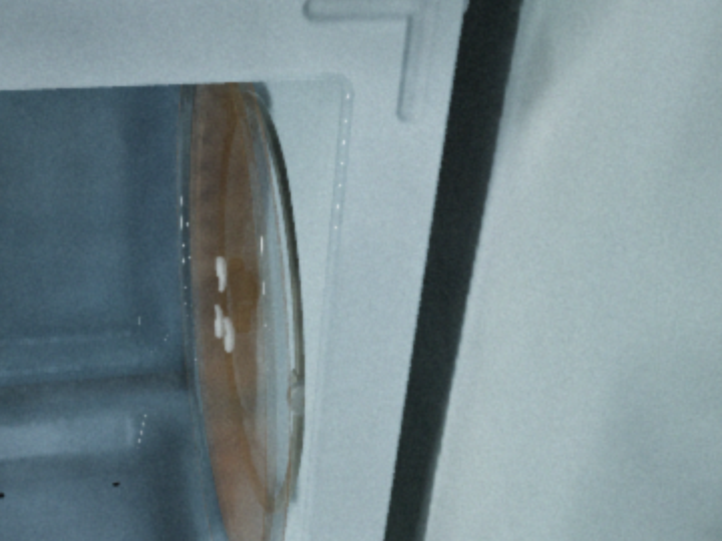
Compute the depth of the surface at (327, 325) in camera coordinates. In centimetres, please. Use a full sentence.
The surface at (327, 325) lies at roughly 26.6 cm from the camera.

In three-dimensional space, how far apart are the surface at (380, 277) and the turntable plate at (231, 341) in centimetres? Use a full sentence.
The direct distance between the surface at (380, 277) and the turntable plate at (231, 341) works out to 13.7 cm.

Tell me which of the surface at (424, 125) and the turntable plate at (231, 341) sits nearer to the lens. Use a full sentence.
Comparing the surface at (424, 125) and the turntable plate at (231, 341), the smaller distance from the camera belongs to the surface at (424, 125).

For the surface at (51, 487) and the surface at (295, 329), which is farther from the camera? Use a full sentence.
Seen from the camera, of the surface at (51, 487) and the surface at (295, 329) the further one is the surface at (51, 487).

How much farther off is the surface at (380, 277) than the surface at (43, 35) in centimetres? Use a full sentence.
Along the viewing axis, the surface at (380, 277) lies beyond the surface at (43, 35) by 6.3 cm.

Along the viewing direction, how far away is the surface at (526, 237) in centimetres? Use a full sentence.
The distance from the camera to the surface at (526, 237) is 25.6 cm.

